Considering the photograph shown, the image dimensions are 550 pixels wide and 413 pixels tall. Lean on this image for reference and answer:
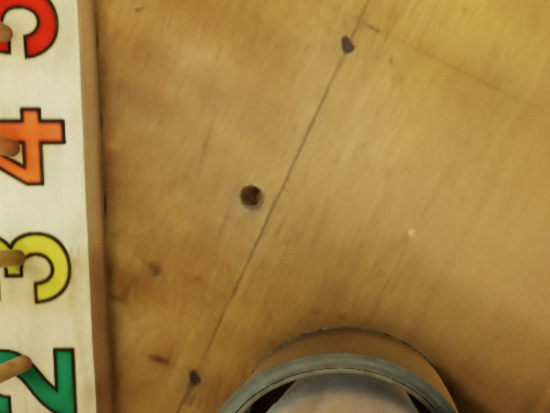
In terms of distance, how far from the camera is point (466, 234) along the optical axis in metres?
0.190

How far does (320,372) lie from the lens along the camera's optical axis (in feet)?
0.495

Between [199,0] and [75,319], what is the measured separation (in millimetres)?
131

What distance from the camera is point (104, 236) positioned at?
218 millimetres

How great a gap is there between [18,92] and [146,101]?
0.142ft

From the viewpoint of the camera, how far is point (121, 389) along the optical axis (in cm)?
21.6

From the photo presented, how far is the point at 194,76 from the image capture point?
0.215 metres

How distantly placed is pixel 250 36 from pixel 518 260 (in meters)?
0.137

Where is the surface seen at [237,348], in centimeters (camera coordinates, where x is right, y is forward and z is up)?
(-1.4, 20.7, -5.9)

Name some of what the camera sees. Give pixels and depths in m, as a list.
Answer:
- grey tape roll (334, 350): 0.157 m

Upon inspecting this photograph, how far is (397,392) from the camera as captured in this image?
0.164m

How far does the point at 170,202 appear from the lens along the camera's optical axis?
215 mm

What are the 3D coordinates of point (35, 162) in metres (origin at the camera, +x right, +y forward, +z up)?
(-0.085, 0.212, 0.014)

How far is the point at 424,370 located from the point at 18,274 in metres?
0.156

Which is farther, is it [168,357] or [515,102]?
[168,357]

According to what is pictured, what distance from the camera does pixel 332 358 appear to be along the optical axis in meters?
0.150
